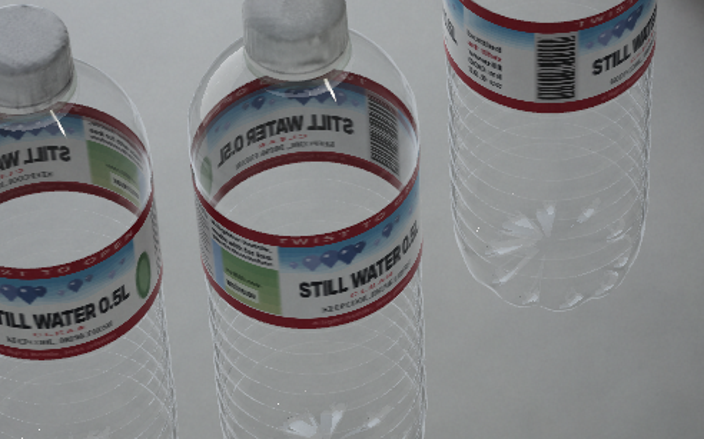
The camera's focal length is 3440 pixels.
Prompt: How much distance lies between the water bottle seen at 510,70 and point 387,285, point to point?
1) 8.4 centimeters
2) 5.0 centimeters
Response: 1

Prompt: For this image, determine the depth of the water bottle seen at 510,70.
1) 101.3 centimeters
2) 51.7 centimeters
Response: 1

Prompt: So how far away from us is point 482,389 in this picture?
1) 565.7 centimeters
2) 187.8 centimeters
3) 108.2 centimeters
4) 326.0 centimeters
Response: 3

